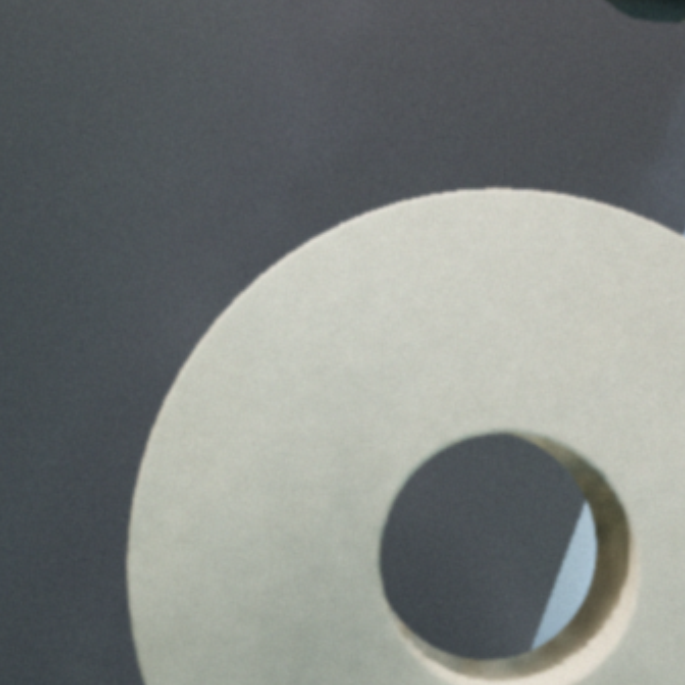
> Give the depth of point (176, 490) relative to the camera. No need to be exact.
About 14cm.
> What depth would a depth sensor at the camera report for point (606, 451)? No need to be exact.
About 14cm.
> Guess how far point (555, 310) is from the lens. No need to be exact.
About 14cm.
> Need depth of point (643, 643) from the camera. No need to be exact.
About 14cm.
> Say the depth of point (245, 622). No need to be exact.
About 14cm.
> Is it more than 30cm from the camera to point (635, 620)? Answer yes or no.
No.
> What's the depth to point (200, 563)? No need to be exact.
About 14cm.
